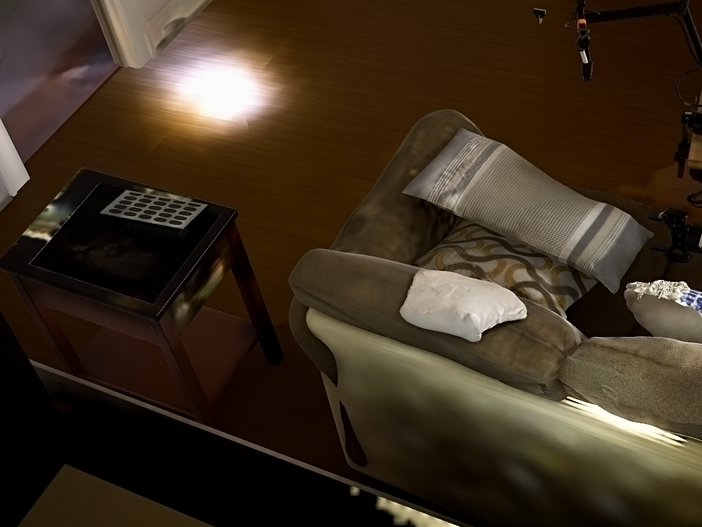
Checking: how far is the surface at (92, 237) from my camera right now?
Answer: approximately 10.7 ft
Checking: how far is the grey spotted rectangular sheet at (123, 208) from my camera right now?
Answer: approximately 10.8 ft
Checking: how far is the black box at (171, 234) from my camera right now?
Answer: approximately 10.4 ft
